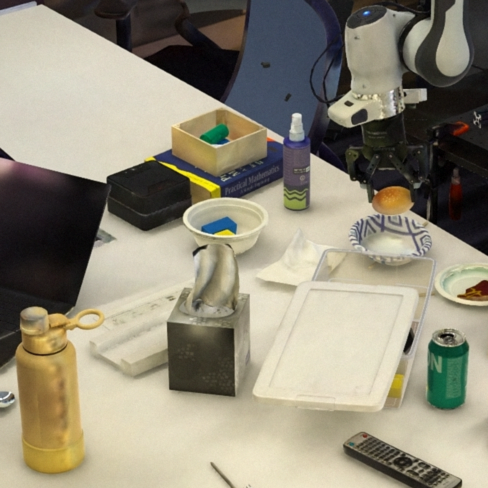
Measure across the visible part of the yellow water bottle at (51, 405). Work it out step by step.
Physical size ~ 25.2 cm
Opposite edges: (43, 473), (62, 314)
Size in the image = sqrt((62 - 43)**2 + (473 - 314)**2) = 160 px
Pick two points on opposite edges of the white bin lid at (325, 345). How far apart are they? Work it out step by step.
Physical size ~ 20.7 cm
Opposite edges: (272, 341), (402, 351)
Size in the image = sqrt((402 - 272)**2 + (351 - 341)**2) = 130 px
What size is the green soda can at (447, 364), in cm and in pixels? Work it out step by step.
Physical size ~ 13.0 cm
Opposite edges: (445, 410), (449, 328)
Size in the image = sqrt((449 - 445)**2 + (410 - 328)**2) = 82 px
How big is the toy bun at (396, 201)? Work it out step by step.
Physical size ~ 6.9 cm
Opposite edges: (372, 201), (411, 201)
Size in the image = 411 - 372 = 39 px
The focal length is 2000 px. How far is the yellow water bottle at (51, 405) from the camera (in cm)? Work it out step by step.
Distance from the camera = focal length * physical size / size in the image = 2000 * 25.2 / 160 = 315.0 cm
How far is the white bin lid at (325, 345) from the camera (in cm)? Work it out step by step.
Distance from the camera = focal length * physical size / size in the image = 2000 * 20.7 / 130 = 318.5 cm
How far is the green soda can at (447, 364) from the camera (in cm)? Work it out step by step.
Distance from the camera = focal length * physical size / size in the image = 2000 * 13.0 / 82 = 317.1 cm
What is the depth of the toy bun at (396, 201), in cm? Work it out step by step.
Distance from the camera = focal length * physical size / size in the image = 2000 * 6.9 / 39 = 353.8 cm
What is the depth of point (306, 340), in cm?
314.1
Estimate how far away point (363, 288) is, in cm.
325.7
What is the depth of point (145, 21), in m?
5.289
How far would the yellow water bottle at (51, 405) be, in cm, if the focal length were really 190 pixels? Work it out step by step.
Distance from the camera = focal length * physical size / size in the image = 190 * 25.2 / 160 = 29.9 cm
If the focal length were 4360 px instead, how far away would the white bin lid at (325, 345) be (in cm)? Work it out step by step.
Distance from the camera = focal length * physical size / size in the image = 4360 * 20.7 / 130 = 694.2 cm
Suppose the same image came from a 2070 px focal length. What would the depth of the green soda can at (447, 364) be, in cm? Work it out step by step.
Distance from the camera = focal length * physical size / size in the image = 2070 * 13.0 / 82 = 328.2 cm
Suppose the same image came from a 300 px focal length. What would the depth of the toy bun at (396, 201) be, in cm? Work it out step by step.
Distance from the camera = focal length * physical size / size in the image = 300 * 6.9 / 39 = 53.1 cm
